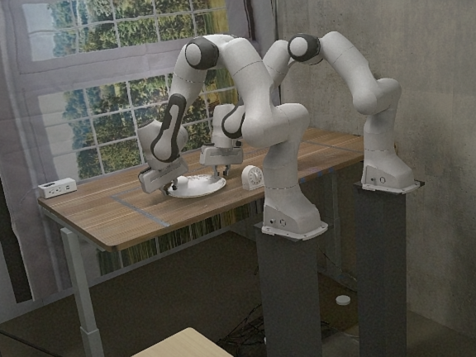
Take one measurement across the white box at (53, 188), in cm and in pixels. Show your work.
True size: about 14.9 cm
Endpoints: (39, 193), (75, 183)
Apparent size = sqrt((75 - 39)^2 + (193 - 183)^2) = 37 px
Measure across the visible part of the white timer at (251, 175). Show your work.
True size: about 9.4 cm
Endpoints: (250, 165), (254, 189)
Apparent size = sqrt((254 - 250)^2 + (189 - 165)^2) = 24 px
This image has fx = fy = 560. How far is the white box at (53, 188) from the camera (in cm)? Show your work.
Distance from the camera = focal length * true size / apparent size = 560 * 14.9 / 37 = 225.5 cm
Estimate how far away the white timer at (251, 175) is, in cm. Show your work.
Distance from the camera = focal length * true size / apparent size = 560 * 9.4 / 24 = 219.3 cm
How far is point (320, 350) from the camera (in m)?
1.975
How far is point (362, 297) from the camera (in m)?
2.277
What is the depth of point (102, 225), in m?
1.972
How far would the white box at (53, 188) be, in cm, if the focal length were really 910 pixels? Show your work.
Distance from the camera = focal length * true size / apparent size = 910 * 14.9 / 37 = 366.5 cm
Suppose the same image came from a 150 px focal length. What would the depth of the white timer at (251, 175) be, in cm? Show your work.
Distance from the camera = focal length * true size / apparent size = 150 * 9.4 / 24 = 58.8 cm
